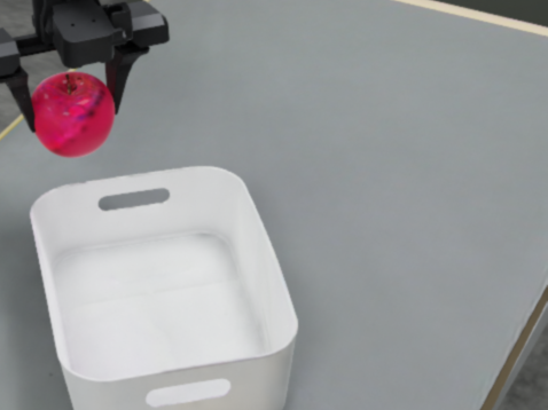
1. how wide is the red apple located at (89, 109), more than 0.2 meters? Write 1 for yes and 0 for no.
0
